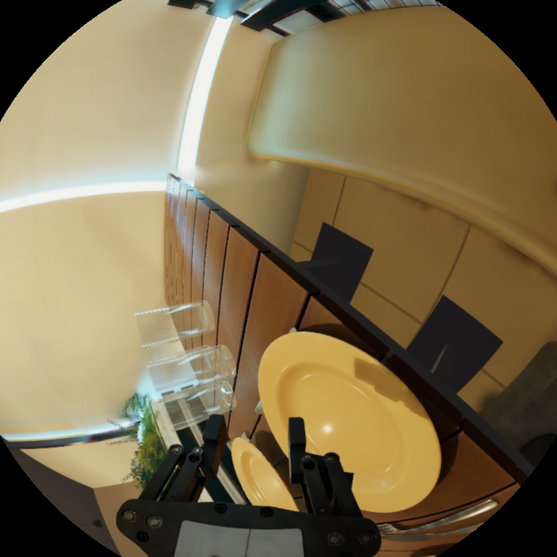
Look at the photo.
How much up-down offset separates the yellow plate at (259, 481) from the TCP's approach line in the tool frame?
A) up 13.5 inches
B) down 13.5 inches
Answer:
B
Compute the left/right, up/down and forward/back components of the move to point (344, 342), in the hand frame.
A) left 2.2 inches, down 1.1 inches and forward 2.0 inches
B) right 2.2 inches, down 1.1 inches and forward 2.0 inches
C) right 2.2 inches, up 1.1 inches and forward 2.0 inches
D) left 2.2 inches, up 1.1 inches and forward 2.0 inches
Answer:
C
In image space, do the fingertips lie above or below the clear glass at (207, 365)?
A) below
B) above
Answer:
A
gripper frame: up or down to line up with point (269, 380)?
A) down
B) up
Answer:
A
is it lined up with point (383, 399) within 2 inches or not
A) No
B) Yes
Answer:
A
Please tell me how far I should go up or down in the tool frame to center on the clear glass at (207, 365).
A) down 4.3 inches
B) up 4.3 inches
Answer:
A
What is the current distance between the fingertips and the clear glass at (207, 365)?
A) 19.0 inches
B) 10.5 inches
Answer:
B
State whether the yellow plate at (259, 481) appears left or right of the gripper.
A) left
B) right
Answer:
A
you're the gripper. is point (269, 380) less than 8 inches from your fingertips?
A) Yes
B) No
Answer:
A
